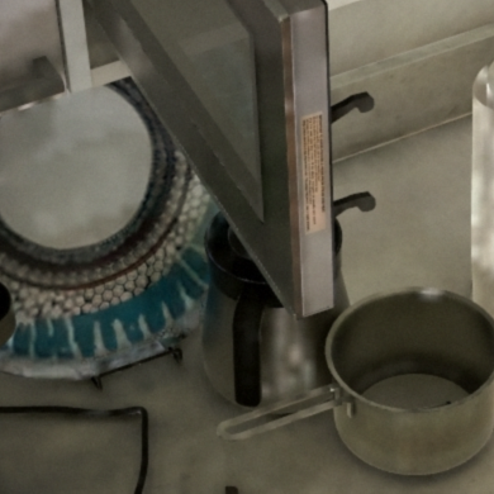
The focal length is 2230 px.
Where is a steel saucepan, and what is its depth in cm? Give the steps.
Location: (436, 357)
Edge pixels: (351, 450), (381, 291)
Size in pixels = √((381 − 351)² + (450 − 291)²) = 162 px
Real size ≈ 16.0 cm
Distance from the camera = focal length × real size / size in pixels = 2230 × 16.0 / 162 = 220.2 cm
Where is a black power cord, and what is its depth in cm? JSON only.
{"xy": [44, 409], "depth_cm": 220.0}
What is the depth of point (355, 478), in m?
2.152
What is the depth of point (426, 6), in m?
2.473
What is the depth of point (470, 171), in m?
2.498
